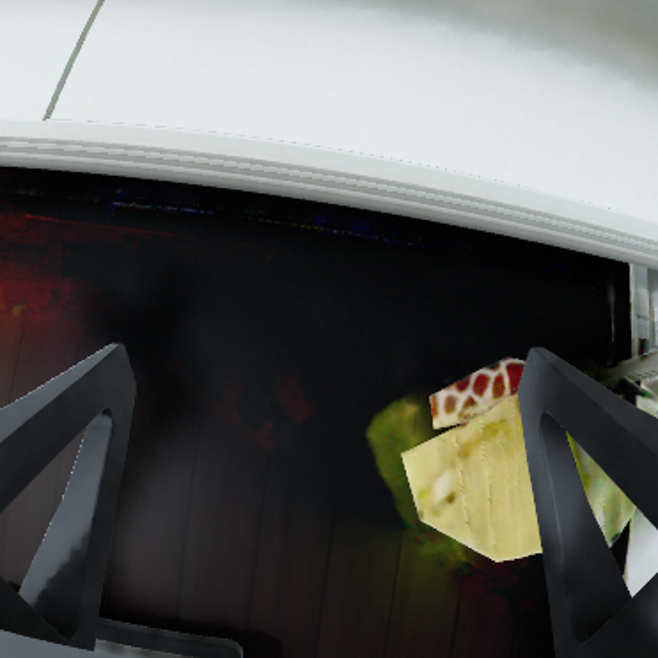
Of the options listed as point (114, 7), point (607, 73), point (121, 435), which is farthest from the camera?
point (607, 73)

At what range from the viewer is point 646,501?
65mm

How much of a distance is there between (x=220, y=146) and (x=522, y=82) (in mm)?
203

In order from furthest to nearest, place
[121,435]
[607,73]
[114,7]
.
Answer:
[607,73], [114,7], [121,435]

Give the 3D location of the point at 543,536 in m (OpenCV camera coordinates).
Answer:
(0.045, 0.044, 0.101)

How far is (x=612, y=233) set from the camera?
0.306 m

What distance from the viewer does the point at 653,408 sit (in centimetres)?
76.5

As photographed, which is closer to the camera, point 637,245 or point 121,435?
point 121,435

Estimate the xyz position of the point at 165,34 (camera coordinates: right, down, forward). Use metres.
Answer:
(-0.107, -0.190, 0.300)

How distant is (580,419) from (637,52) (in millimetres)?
401

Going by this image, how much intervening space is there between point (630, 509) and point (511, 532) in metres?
0.265

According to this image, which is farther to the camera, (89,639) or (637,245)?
(637,245)

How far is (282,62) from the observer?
0.991 ft

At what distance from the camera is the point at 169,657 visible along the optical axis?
652 millimetres

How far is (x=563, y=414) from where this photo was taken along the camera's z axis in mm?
94

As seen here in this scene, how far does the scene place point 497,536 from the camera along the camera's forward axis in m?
0.641

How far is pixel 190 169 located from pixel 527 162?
207mm

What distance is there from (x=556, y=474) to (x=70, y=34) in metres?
0.374

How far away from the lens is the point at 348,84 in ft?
0.993

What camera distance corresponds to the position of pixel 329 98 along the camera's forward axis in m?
0.299

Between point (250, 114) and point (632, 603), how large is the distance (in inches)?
11.66

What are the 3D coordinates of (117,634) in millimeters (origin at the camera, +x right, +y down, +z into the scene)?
(-328, 473, 695)
